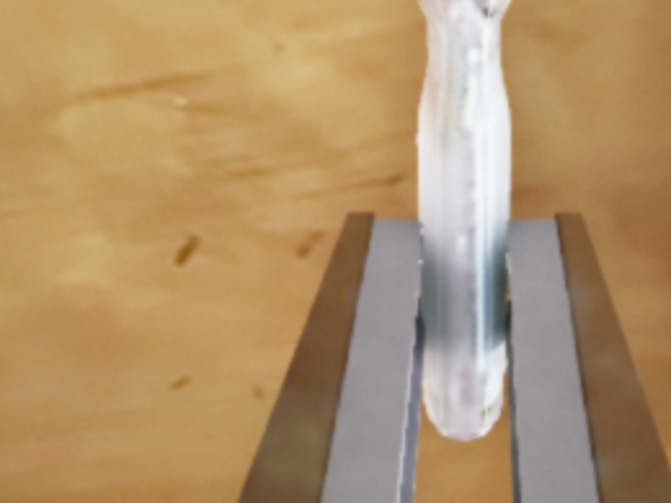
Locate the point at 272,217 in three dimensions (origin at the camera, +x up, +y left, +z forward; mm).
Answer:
(7, 11, 173)

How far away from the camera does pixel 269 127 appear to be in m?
0.166

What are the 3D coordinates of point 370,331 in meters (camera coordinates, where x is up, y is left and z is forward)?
(-0.010, -0.005, 0.114)

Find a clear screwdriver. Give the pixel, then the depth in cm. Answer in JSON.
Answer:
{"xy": [470, 171], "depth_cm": 12.5}

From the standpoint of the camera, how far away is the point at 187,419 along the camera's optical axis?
7.63 inches

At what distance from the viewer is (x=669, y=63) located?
0.491 ft

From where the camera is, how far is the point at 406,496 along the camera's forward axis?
11.1cm

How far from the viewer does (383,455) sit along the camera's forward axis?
9.6 cm

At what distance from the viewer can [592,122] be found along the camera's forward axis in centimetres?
15.6

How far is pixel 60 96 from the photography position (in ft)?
0.556

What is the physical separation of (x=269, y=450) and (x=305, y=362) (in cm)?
1.4

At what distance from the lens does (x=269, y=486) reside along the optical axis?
0.093 m
